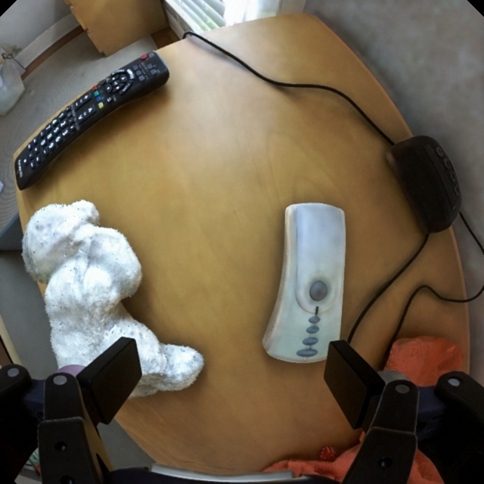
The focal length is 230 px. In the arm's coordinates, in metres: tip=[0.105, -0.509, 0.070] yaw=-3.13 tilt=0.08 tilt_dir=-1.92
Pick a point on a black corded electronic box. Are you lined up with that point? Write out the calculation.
Black corded electronic box: at (411, 159)
Going straight down, the gripper lands at: (234, 304)
Error right in the image: about 0.173 m
Error up in the image: about 0.133 m
Image right, in the arm's axes = (cos(yaw), sin(yaw)) = (cos(-3.13), sin(-3.13)) = (-1.000, -0.012)
Image up, in the arm's axes = (-sin(yaw), cos(yaw)) = (0.012, -1.000)
Move = error right * image right + error up * image up = 0.173 * (-1.000, -0.012) + 0.133 * (0.012, -1.000) = (-0.171, -0.135) m
Target = tip + move = (0.105, -0.509) + (-0.171, -0.135) = (-0.066, -0.644) m
Distance to move = sqrt((-0.171)^2 + (-0.135)^2) = 0.218 m
Lined up (within 0.02 m)? 0.218 >= 0.02, so no
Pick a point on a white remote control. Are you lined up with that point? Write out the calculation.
White remote control: at (306, 293)
Going straight down, the gripper lands at: (234, 304)
Error right in the image: about 0.052 m
Error up in the image: about 0.015 m
Image right, in the arm's axes = (cos(yaw), sin(yaw)) = (cos(-3.13), sin(-3.13)) = (-1.000, -0.012)
Image up, in the arm's axes = (-sin(yaw), cos(yaw)) = (0.012, -1.000)
Move = error right * image right + error up * image up = 0.052 * (-1.000, -0.012) + 0.015 * (0.012, -1.000) = (-0.052, -0.016) m
Target = tip + move = (0.105, -0.509) + (-0.052, -0.016) = (0.053, -0.525) m
Distance to move = sqrt((-0.052)^2 + (-0.016)^2) = 0.054 m
Lined up (within 0.02 m)? 0.054 >= 0.02, so no
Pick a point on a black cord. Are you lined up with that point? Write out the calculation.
Black cord: at (308, 86)
Going straight down, the gripper lands at: (234, 304)
Error right in the image: about 0.073 m
Error up in the image: about 0.206 m
Image right, in the arm's axes = (cos(yaw), sin(yaw)) = (cos(-3.13), sin(-3.13)) = (-1.000, -0.012)
Image up, in the arm's axes = (-sin(yaw), cos(yaw)) = (0.012, -1.000)
Move = error right * image right + error up * image up = 0.073 * (-1.000, -0.012) + 0.206 * (0.012, -1.000) = (-0.071, -0.207) m
Target = tip + move = (0.105, -0.509) + (-0.071, -0.207) = (0.034, -0.716) m
Distance to move = sqrt((-0.071)^2 + (-0.207)^2) = 0.219 m
Lined up (within 0.02 m)? 0.219 >= 0.02, so no
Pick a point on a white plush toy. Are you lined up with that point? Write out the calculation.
White plush toy: at (96, 263)
Going straight down, the gripper lands at: (234, 304)
Error right in the image: about -0.101 m
Error up in the image: about 0.037 m
Image right, in the arm's axes = (cos(yaw), sin(yaw)) = (cos(-3.13), sin(-3.13)) = (-1.000, -0.012)
Image up, in the arm's axes = (-sin(yaw), cos(yaw)) = (0.012, -1.000)
Move = error right * image right + error up * image up = -0.101 * (-1.000, -0.012) + 0.037 * (0.012, -1.000) = (0.101, -0.036) m
Target = tip + move = (0.105, -0.509) + (0.101, -0.036) = (0.206, -0.545) m
Distance to move = sqrt(0.101^2 + (-0.036)^2) = 0.107 m
Lined up (within 0.02 m)? 0.107 >= 0.02, so no
